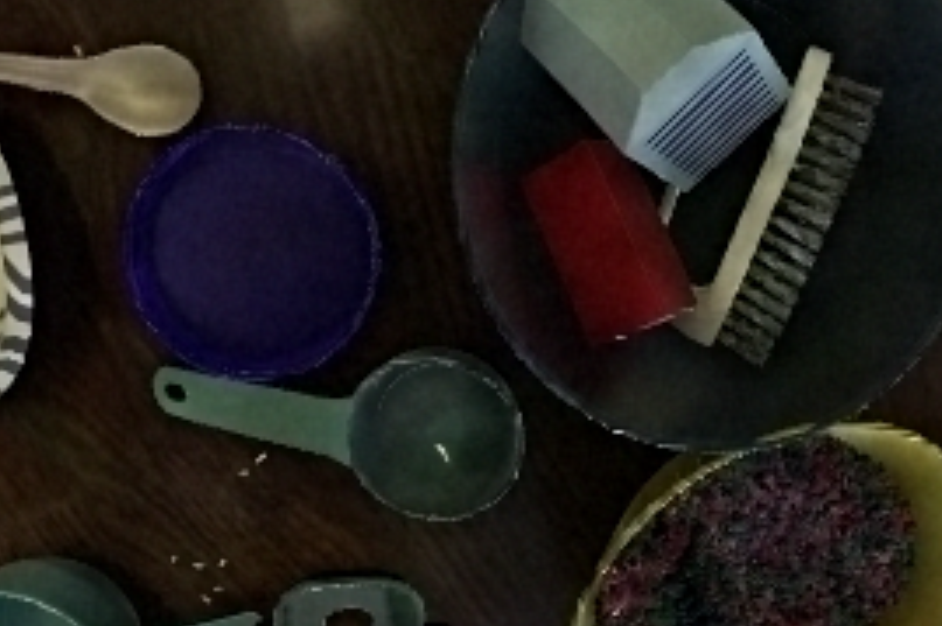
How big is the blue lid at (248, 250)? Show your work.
Actual size ≈ 9.7 cm
Edges: (157, 159), (342, 344)
Size in pixels = √((342 - 157)² + (344 - 159)²) = 262 px
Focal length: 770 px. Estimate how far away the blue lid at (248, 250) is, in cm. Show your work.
Depth = focal length · actual size / size in pixels = 770 · 9.7 / 262 = 28.5 cm
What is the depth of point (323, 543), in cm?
32.1
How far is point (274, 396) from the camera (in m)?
0.277
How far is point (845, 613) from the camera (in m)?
0.276
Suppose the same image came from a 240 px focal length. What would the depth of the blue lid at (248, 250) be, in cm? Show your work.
Depth = focal length · actual size / size in pixels = 240 · 9.7 / 262 = 8.9 cm
